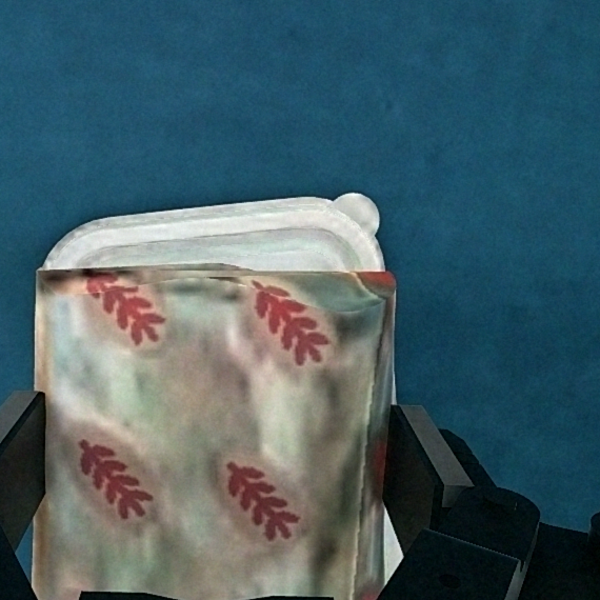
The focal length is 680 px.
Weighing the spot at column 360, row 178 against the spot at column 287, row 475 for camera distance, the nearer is the spot at column 287, row 475.
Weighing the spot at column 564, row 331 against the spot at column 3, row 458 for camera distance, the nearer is the spot at column 3, row 458.
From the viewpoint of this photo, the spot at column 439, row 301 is 25.6 cm away.
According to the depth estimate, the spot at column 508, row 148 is 24.4 cm from the camera.
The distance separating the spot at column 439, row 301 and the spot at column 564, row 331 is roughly 5.0 cm.
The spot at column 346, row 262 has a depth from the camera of 24.6 cm.
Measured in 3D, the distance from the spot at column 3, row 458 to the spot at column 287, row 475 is 5.3 cm.
